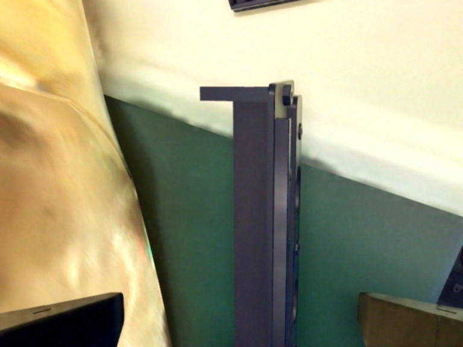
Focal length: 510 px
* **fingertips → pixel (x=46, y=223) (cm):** 12.9
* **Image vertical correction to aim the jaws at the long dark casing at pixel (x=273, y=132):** up
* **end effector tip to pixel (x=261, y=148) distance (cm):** 8.1
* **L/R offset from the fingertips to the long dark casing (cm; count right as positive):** +1.2
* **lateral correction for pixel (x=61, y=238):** left
